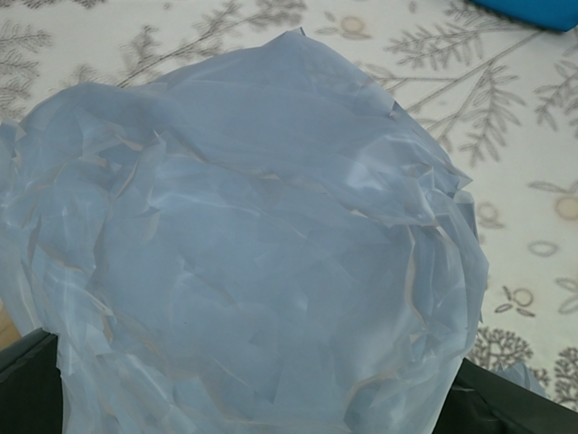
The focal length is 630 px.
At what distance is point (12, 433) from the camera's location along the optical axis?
0.107 meters

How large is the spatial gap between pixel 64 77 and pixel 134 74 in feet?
0.075

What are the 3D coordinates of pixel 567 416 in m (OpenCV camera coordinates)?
(0.039, 0.028, 0.088)

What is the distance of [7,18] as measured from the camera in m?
0.216

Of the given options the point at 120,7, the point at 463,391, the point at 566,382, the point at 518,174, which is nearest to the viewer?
the point at 463,391

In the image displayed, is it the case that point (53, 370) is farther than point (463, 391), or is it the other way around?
point (53, 370)

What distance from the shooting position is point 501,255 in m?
0.188

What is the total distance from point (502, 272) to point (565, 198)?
35 mm

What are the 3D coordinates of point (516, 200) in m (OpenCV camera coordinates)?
(0.071, -0.005, 0.197)

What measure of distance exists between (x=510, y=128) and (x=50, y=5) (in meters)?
0.164

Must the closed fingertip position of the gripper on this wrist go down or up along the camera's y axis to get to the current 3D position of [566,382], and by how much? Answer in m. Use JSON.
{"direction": "down", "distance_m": 0.024}

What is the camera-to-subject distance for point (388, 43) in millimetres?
221

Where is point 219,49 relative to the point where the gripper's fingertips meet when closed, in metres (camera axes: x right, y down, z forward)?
(-0.011, -0.078, 0.072)

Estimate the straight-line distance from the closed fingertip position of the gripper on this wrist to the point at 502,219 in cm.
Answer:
9.5

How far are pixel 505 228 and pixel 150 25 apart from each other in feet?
0.449

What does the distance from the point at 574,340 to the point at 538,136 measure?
0.225ft

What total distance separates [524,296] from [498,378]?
0.085m

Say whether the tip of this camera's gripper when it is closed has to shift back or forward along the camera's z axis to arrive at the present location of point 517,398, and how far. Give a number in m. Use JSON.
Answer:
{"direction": "back", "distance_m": 0.048}

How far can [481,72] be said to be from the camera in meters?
0.218

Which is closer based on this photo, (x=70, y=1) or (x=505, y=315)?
(x=505, y=315)

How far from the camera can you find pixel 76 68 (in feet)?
0.684

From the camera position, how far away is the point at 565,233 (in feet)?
0.632

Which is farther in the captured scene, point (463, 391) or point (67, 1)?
point (67, 1)

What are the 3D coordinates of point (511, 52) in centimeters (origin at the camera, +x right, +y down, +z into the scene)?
(7.9, -5.8, 22.2)

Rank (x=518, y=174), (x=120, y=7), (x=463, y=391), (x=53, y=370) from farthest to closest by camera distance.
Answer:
(x=120, y=7) > (x=518, y=174) > (x=53, y=370) > (x=463, y=391)

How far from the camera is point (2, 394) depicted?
4.00 inches

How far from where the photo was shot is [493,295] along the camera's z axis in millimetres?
182
